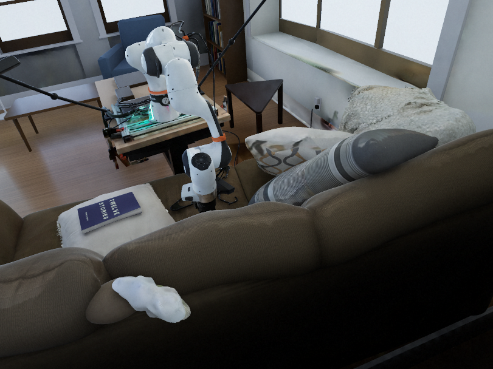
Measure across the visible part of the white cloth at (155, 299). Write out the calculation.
True span ≈ 17.7 cm
Edges: (114, 280), (189, 315)
Span in the image = √((189 − 114)² + (315 − 280)²) = 83 px
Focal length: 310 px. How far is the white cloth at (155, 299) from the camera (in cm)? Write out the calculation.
Depth = focal length × true span ÷ span in the image = 310 × 17.7 ÷ 83 = 66.1 cm
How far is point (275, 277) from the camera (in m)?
0.765
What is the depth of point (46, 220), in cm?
142.7
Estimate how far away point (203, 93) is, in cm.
189.7
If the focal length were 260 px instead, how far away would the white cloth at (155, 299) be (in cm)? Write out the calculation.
Depth = focal length × true span ÷ span in the image = 260 × 17.7 ÷ 83 = 55.4 cm
